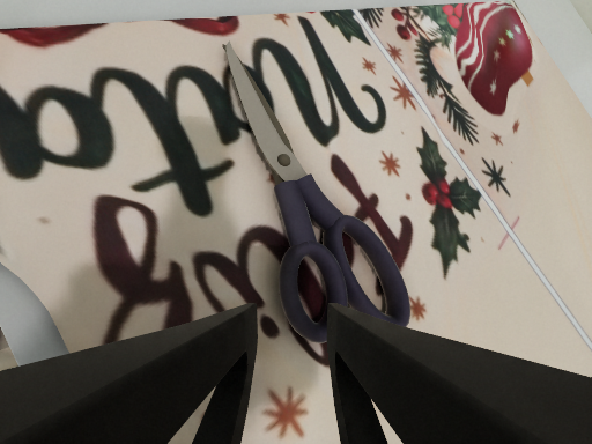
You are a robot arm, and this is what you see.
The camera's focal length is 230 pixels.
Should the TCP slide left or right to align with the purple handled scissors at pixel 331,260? Right
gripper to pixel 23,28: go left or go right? Left
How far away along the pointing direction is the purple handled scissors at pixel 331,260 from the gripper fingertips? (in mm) 50 millimetres
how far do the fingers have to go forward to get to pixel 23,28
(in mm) 59 millimetres
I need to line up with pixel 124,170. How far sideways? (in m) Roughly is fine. Left 0.08 metres
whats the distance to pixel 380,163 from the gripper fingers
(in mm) 143 millimetres
